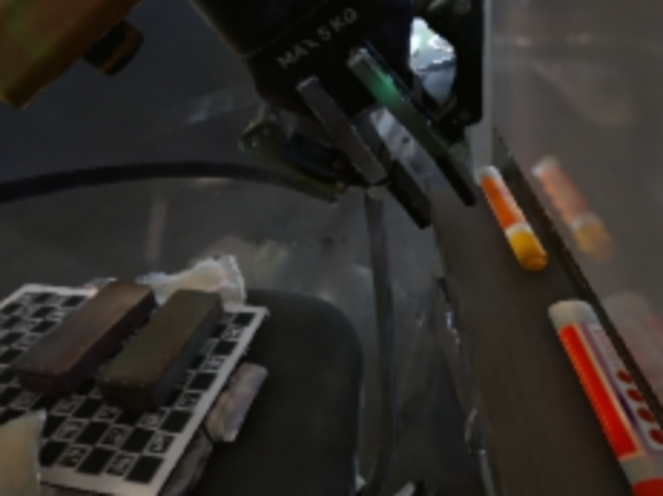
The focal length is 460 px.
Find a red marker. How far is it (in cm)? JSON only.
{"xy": [638, 457], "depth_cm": 19.2}
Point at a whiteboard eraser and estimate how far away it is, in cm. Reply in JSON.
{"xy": [81, 359], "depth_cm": 40.5}
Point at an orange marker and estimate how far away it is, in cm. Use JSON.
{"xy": [509, 216], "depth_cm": 33.4}
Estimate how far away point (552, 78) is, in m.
0.284
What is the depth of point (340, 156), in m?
0.254
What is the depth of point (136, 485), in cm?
32.8
